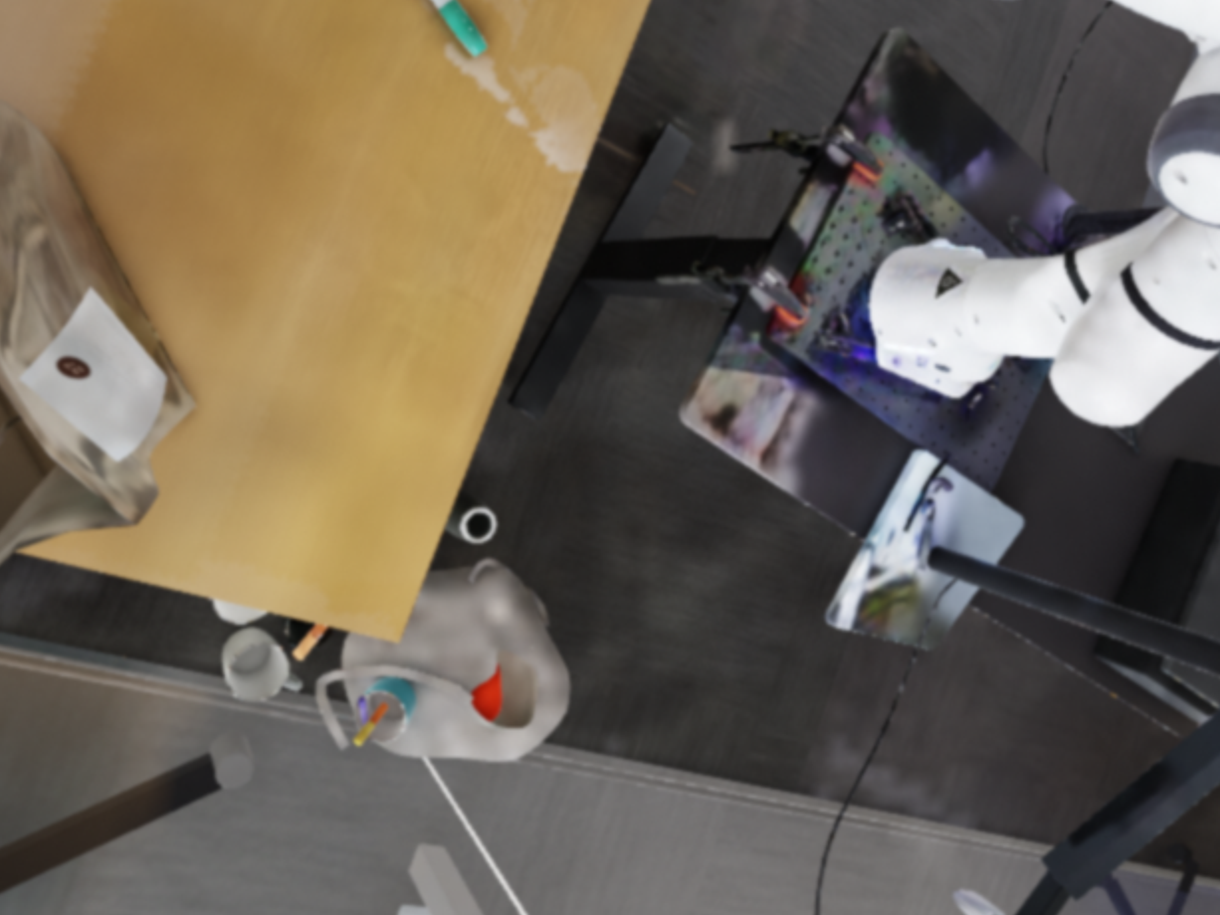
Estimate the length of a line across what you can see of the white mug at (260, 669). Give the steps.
Real span ≈ 12.0 cm
Edge pixels: (248, 628), (268, 697)
Apparent span = √((268 - 248)² + (697 - 628)²) = 72 px
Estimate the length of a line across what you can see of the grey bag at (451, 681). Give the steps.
Real span ≈ 36.1 cm
Edge pixels: (375, 741), (545, 610)
Apparent span = √((545 - 375)² + (741 - 610)²) = 215 px
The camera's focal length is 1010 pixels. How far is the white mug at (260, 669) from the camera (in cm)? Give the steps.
Depth = focal length × real span / apparent span = 1010 × 12.0 / 72 = 168.3 cm
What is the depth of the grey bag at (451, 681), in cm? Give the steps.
Depth = focal length × real span / apparent span = 1010 × 36.1 / 215 = 169.6 cm
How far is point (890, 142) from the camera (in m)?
1.297
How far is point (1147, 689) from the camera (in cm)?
164.6
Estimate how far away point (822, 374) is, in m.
1.280
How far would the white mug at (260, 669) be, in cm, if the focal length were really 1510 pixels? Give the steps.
Depth = focal length × real span / apparent span = 1510 × 12.0 / 72 = 251.7 cm
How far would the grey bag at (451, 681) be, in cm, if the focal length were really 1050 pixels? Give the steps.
Depth = focal length × real span / apparent span = 1050 × 36.1 / 215 = 176.3 cm
